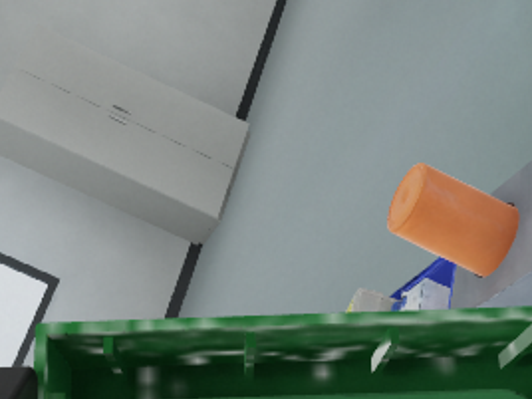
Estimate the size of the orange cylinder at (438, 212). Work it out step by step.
True span ~ 7.7 cm
Opposite edges: (395, 191), (510, 247)
Span in the image = sqrt((510 - 395)**2 + (247 - 191)**2) = 128 px
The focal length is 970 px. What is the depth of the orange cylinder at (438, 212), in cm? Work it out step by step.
Distance from the camera = focal length * true span / span in the image = 970 * 7.7 / 128 = 58.4 cm
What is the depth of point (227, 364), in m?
0.12
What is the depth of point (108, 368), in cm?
12.3
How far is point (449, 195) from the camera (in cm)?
57.7
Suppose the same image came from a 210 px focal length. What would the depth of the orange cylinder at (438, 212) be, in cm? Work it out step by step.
Distance from the camera = focal length * true span / span in the image = 210 * 7.7 / 128 = 12.6 cm
